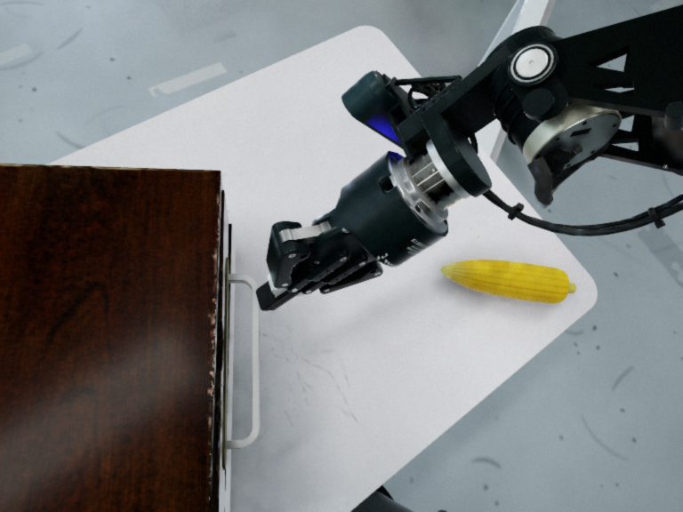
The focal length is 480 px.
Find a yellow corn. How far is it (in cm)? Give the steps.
Pixel: (519, 278)
Edge pixels: (440, 269), (576, 289)
Size in the image = √((576 - 440)² + (289 - 269)²) = 137 px
Physical size ≈ 19.7 cm
Distance = focal length · physical size / size in the image = 480 · 19.7 / 137 = 69.0 cm
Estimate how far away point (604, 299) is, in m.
1.587
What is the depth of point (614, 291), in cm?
160.3
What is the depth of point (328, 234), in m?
0.349
